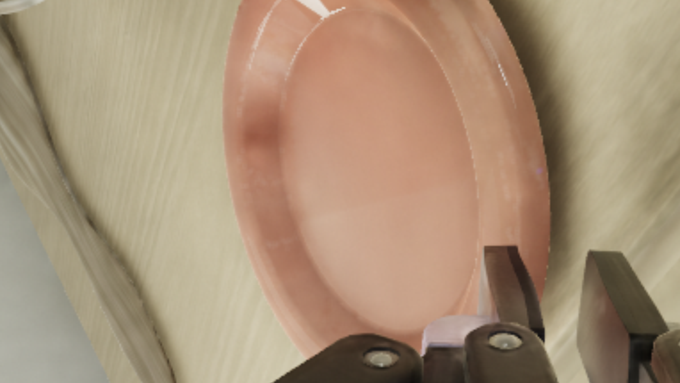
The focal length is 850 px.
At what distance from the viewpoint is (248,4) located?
0.252 meters

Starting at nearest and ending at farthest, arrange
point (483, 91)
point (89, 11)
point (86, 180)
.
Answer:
point (483, 91) → point (89, 11) → point (86, 180)

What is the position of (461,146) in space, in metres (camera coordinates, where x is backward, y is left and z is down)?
(-0.204, -0.029, -0.011)

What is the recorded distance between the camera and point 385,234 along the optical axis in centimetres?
23.6

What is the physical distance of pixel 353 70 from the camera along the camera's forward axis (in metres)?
0.234

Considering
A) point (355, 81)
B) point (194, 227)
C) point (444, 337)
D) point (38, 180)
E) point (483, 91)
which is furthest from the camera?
point (38, 180)

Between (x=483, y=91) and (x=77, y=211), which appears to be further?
(x=77, y=211)

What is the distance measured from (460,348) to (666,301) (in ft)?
1.027

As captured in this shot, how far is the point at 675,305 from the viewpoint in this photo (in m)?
0.405

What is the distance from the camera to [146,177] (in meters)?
0.374

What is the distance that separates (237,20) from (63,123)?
22.1cm

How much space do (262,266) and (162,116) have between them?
0.102m

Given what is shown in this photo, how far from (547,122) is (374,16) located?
0.060 meters

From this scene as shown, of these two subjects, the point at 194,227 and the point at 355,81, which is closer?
the point at 355,81

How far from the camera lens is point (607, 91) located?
171mm

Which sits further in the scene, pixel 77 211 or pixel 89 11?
pixel 77 211

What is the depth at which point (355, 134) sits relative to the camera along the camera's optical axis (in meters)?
0.239

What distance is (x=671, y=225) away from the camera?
0.559 ft

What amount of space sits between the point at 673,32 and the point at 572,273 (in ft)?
0.188

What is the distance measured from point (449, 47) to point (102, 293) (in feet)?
0.984

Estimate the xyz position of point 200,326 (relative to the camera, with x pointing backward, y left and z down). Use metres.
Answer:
(-0.359, 0.058, 0.057)

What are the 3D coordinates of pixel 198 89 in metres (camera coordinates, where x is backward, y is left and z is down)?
(-0.318, 0.051, -0.037)

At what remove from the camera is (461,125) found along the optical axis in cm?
20.3
